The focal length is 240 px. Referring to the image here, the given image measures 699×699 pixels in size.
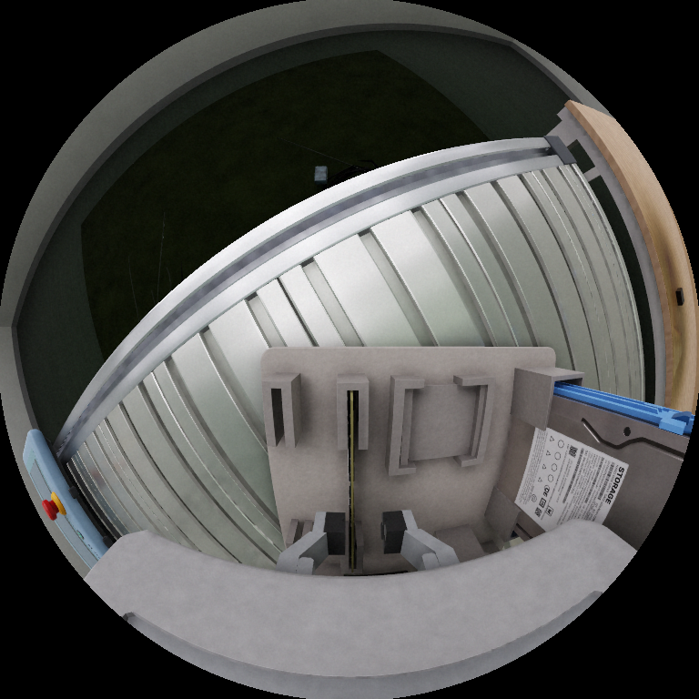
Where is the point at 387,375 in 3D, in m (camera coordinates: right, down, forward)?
(0.021, 0.015, 0.136)

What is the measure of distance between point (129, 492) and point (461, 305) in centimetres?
35.5

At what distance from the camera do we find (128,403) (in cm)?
14.0

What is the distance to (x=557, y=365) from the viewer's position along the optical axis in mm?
145

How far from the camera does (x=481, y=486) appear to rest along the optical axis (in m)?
0.14

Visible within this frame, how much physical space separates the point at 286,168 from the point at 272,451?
1.12 metres

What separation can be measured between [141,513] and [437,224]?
381 mm

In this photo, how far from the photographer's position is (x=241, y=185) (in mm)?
831

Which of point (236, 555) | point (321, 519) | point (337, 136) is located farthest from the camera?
point (337, 136)

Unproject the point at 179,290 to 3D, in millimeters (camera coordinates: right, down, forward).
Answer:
(-117, -40, 136)

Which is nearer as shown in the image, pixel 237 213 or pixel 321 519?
pixel 321 519

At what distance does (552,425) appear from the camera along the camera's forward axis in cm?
9.9

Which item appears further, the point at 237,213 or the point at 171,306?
the point at 237,213

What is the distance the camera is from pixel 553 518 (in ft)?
0.26

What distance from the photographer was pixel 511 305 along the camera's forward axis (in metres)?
0.14

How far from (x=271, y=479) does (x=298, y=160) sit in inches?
45.77

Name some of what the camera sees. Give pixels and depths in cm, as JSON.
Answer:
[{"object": "ram stick", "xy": [351, 443], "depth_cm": 10.7}]

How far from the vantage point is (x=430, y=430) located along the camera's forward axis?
0.13m
